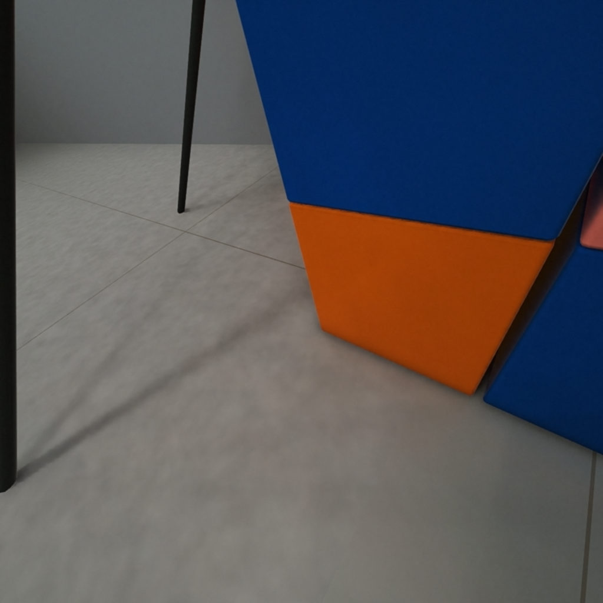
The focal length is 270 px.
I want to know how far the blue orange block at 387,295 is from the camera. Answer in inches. approximately 7.8 in
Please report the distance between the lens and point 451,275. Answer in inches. approximately 6.1 in
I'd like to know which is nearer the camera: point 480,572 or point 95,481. point 480,572
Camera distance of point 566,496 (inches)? approximately 6.7 in
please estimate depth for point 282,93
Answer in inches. approximately 5.5 in
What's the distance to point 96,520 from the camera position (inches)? approximately 8.6 in
